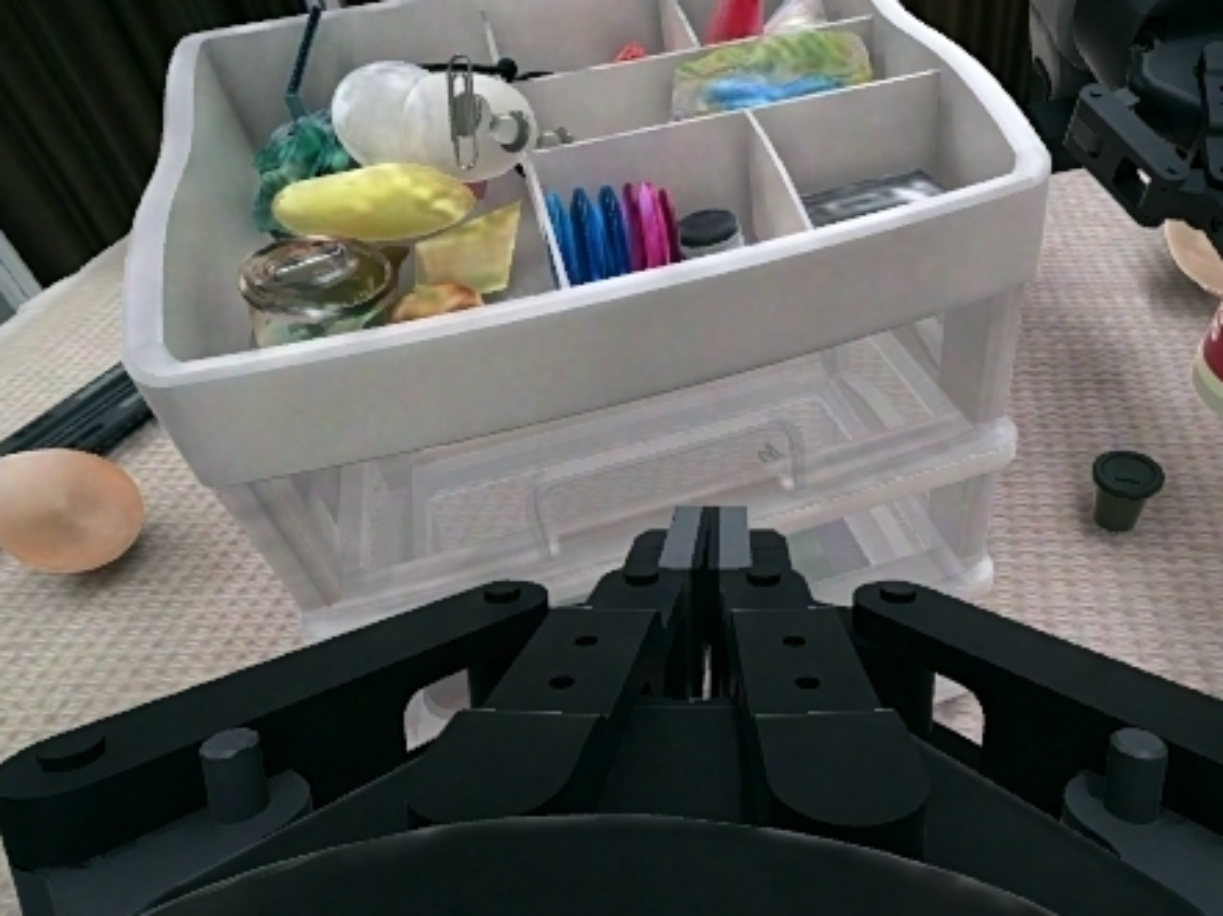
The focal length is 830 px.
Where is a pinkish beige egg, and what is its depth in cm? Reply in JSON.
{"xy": [26, 496], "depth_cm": 39.7}
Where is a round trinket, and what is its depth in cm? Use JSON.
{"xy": [333, 297], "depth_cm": 20.1}
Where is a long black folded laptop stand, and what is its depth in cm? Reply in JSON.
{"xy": [103, 405], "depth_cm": 53.0}
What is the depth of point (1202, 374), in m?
0.358
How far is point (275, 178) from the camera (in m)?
0.242
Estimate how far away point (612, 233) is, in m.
0.194
